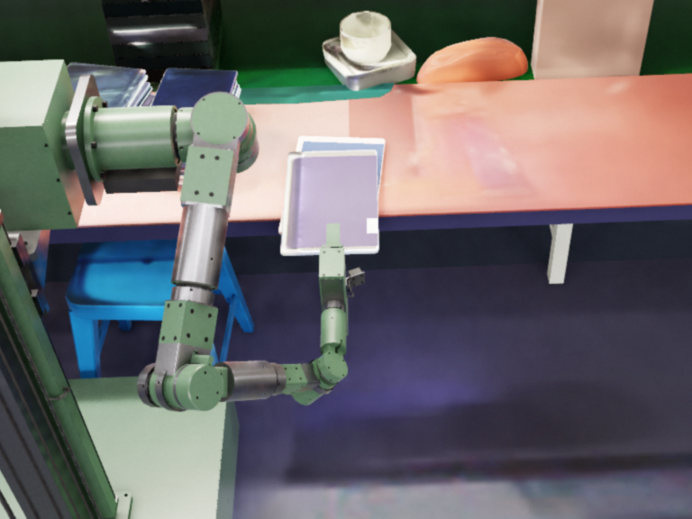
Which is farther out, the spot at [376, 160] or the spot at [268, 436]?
the spot at [268, 436]
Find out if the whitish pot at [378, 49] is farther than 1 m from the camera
yes
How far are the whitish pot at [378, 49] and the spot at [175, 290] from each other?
about 1.02 m
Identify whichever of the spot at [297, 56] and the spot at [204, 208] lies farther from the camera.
the spot at [297, 56]
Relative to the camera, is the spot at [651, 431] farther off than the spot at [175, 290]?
yes
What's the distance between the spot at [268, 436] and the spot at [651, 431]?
about 0.92 m
